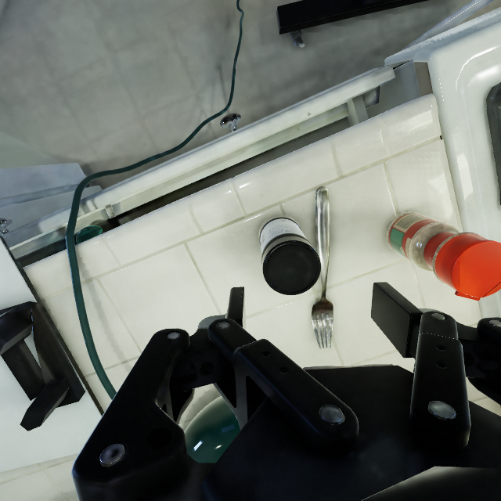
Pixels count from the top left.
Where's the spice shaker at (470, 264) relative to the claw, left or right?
Right.

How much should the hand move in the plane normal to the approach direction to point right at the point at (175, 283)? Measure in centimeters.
Left by 11.4cm, down by 6.3cm.

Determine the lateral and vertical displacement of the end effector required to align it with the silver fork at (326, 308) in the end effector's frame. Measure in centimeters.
Right by 5.7cm, down by 9.1cm.

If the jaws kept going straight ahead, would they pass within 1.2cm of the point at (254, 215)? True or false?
False.

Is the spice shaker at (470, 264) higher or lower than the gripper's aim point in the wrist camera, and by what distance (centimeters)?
Up by 0.2cm.

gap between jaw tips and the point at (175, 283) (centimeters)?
20.9cm.

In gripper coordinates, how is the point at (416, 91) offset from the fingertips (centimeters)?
Right by 14.4cm, up by 14.0cm, forward by 19.6cm.

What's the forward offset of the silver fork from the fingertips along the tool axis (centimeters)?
15.9cm.

